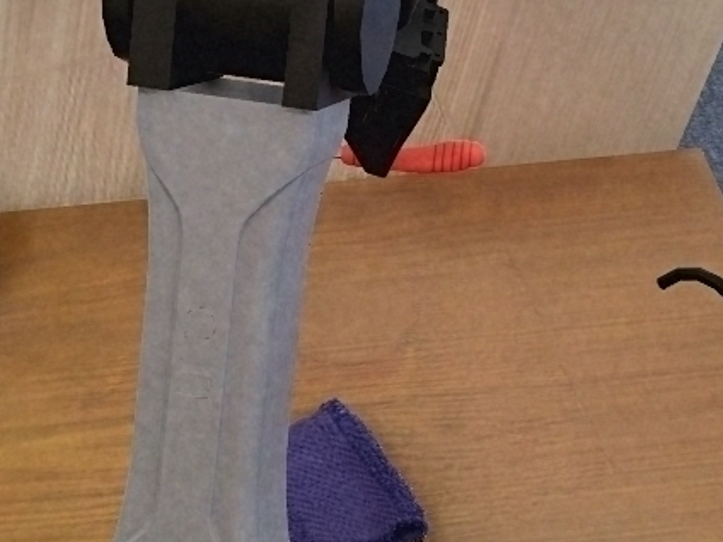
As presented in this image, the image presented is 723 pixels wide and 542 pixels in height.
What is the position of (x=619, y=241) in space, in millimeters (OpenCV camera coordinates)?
(163, -19, 1040)

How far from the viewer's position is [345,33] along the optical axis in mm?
527

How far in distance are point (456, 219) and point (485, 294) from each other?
72mm

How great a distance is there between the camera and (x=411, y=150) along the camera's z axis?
918mm

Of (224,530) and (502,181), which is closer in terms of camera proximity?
(224,530)

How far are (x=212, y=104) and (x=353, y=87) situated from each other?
0.156ft

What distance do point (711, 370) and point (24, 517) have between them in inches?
15.64

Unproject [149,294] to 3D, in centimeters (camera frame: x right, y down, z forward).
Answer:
(-7.3, 0.8, 56.4)

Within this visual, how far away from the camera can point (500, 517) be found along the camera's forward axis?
87.9 centimetres

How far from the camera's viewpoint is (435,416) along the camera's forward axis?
932 mm

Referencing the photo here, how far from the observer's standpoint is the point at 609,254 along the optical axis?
3.383 feet

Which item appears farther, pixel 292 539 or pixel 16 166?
pixel 16 166

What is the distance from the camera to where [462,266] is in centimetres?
102.5

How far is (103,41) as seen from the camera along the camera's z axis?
39.08 inches

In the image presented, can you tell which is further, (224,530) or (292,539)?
(292,539)

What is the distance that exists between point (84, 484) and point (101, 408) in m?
0.057

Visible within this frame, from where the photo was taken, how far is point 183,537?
574 mm
